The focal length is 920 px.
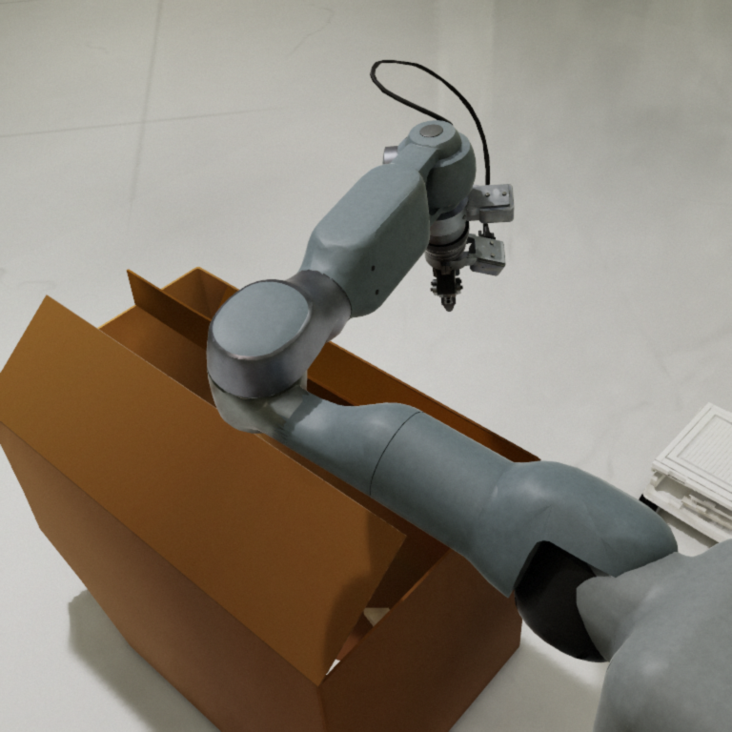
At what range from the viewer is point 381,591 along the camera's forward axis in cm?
158.9

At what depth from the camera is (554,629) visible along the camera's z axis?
69.8 cm

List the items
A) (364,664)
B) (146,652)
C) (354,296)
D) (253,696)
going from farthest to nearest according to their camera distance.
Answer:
(146,652)
(253,696)
(364,664)
(354,296)

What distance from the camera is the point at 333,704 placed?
1.025 m

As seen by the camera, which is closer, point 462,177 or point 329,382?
point 462,177

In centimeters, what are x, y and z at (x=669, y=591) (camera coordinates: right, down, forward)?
(21.7, 16.1, 65.7)

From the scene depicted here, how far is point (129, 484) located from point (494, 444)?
480 millimetres

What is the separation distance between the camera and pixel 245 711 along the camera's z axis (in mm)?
1248

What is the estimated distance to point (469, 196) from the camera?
1106 millimetres

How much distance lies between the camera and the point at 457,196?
1.045 metres

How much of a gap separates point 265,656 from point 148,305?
24.37 inches

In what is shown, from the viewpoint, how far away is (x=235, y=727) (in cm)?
133.9

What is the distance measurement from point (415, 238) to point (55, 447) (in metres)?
0.591

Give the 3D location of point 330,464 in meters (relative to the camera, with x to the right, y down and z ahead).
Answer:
(-0.031, 0.085, 0.793)

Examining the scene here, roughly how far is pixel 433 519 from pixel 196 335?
71.5 centimetres

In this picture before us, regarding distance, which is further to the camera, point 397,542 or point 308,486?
point 308,486

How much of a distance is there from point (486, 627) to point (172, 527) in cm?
49.5

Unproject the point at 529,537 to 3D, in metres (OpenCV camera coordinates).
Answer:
(0.125, 0.131, 0.700)

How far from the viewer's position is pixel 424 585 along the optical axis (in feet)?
3.540

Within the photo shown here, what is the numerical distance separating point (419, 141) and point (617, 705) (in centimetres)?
63.7

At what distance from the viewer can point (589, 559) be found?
0.681m

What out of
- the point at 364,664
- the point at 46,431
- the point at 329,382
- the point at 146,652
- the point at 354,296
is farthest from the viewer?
the point at 146,652

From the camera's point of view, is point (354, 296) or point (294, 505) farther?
point (294, 505)
